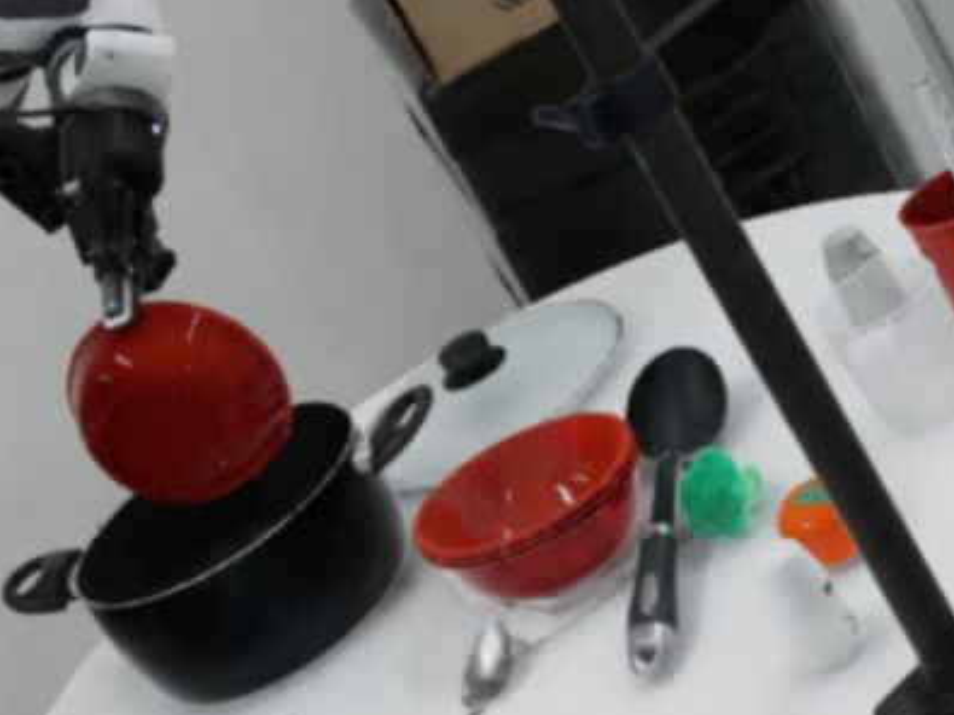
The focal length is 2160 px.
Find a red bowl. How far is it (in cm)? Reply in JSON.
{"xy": [206, 404], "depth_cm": 147.5}
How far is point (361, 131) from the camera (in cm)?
266.7
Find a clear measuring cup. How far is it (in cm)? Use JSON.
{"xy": [873, 315], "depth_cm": 141.8}
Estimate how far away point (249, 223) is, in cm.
269.1
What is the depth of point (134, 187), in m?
1.573
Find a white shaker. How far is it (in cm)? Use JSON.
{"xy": [822, 650], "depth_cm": 119.4}
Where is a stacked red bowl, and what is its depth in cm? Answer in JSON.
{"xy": [513, 573], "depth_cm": 139.3}
